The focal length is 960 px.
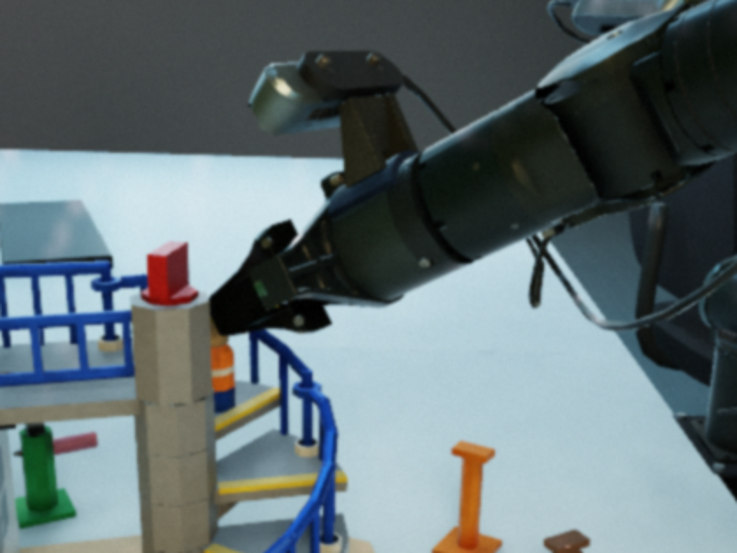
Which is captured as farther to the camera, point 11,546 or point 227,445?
point 227,445

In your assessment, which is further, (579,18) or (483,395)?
(483,395)

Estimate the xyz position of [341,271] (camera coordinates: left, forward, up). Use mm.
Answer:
(13, 452, 2)

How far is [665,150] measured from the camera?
0.374 meters

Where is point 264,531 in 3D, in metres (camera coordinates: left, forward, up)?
(0.058, 0.526, -0.141)

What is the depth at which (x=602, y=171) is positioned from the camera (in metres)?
0.388

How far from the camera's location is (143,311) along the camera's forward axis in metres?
0.471

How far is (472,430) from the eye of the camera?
0.827 meters

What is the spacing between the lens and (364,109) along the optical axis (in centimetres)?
45.2

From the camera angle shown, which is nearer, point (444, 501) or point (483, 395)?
point (444, 501)

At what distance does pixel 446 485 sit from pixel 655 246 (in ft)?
4.159

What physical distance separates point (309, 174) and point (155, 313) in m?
1.689

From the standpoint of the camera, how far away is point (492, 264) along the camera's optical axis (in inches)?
55.10

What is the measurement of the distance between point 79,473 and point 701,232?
4.452ft

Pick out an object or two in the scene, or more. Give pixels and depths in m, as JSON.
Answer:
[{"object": "guard rail", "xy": [60, 320], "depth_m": 0.472}, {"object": "newel post", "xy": [186, 351], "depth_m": 0.475}]

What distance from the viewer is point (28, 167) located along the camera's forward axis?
2132 mm

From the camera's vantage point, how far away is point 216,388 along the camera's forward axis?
539mm

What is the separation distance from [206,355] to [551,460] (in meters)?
0.384
